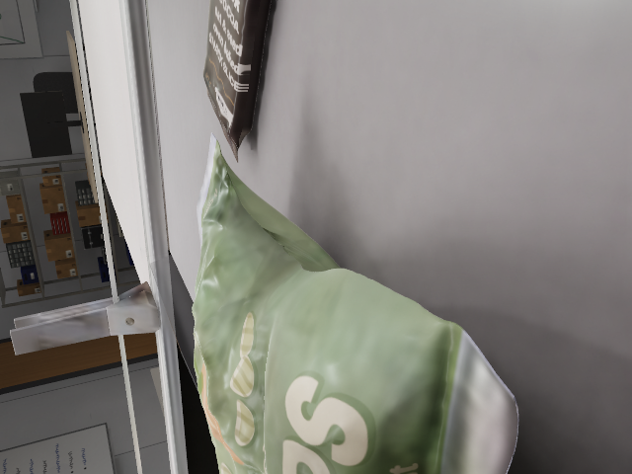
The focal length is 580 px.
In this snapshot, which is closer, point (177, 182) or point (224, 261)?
point (224, 261)

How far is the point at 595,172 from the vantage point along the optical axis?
4.55 inches

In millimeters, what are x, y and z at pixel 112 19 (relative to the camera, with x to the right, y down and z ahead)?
(-443, -473, 1252)

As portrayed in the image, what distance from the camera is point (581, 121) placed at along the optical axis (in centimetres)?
11.7

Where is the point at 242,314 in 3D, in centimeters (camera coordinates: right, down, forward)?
(-2.5, 2.6, 19.6)

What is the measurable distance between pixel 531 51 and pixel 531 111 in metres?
0.01

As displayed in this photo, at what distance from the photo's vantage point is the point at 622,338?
0.380 feet

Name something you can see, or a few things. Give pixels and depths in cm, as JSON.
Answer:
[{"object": "dark brown snack bar", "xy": [231, 24], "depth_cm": 27.0}, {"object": "green chip bag", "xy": [429, 395], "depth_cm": 11.2}]

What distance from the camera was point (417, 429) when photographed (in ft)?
0.38

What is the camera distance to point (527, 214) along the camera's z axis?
0.14 meters

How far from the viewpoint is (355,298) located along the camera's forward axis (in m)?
0.13

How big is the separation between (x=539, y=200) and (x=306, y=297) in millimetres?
63

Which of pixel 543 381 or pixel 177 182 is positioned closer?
pixel 543 381

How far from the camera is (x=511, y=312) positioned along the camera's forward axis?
145 mm

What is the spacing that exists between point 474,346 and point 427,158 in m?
0.08

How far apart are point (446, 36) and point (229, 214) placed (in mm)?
108

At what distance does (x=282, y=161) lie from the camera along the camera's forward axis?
0.28 meters

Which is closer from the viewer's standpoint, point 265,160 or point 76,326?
point 265,160
